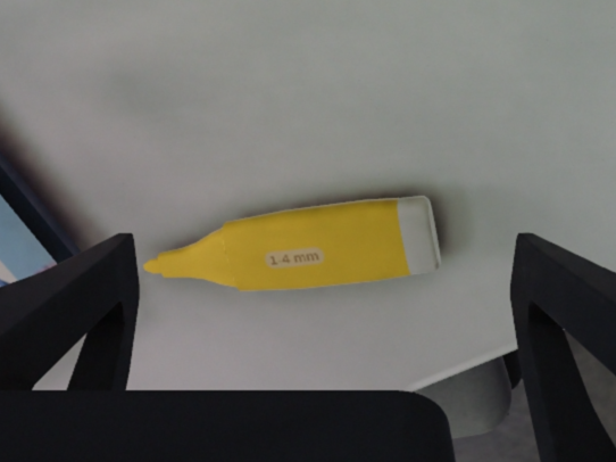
move needed by the fingertips to reach the point at (313, 285), gripper frame
Measure in mm. Use signs: + is right and down and forward.
(-3, +80, +106)

Relative move from jaws to the point at (257, 278)? Measure in mm. Count right and down and forward as positive.
(-21, +79, +108)

State the lateral offset of the yellow highlighter with respect to the gripper tips. Measure in mm. Use signs: + is right.
-4

After going 200mm forward, am I still short of the yellow highlighter? Reply YES or NO.
NO

